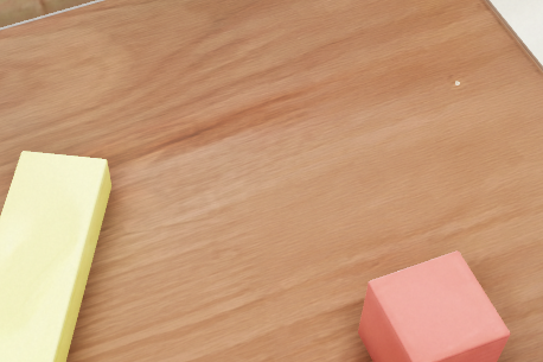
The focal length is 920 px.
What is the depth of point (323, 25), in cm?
35.3
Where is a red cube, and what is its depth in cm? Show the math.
Location: (428, 315)
Opposite edges: (368, 353), (494, 307)
Size in pixels = √((494 - 368)² + (353 - 307)²) = 134 px
True size ≈ 4.0 cm
Depth = focal length × true size / size in pixels = 920 × 4.0 / 134 = 27.5 cm
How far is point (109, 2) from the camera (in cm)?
36.2
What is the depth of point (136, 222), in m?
0.31
